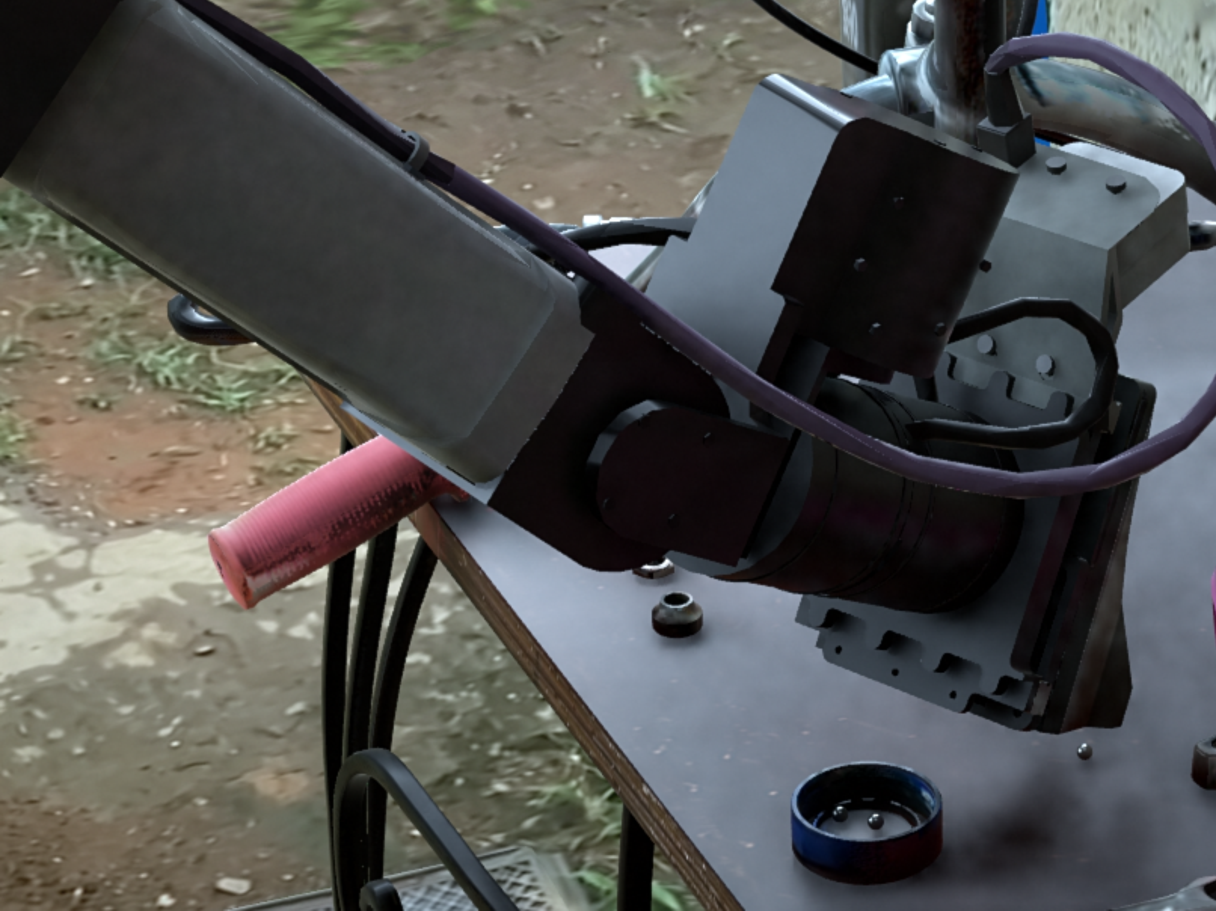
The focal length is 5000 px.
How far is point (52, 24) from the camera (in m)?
1.064
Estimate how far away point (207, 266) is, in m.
1.137
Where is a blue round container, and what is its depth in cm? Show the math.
Position in the image: (850, 852)
Opposite edges: (790, 823), (942, 823)
Size in the image = 942 - 790 = 152 px
True size ≈ 4.3 cm
Distance = focal length × true size / size in the image = 5000 × 4.3 / 152 = 141.4 cm
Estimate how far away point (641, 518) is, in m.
1.226
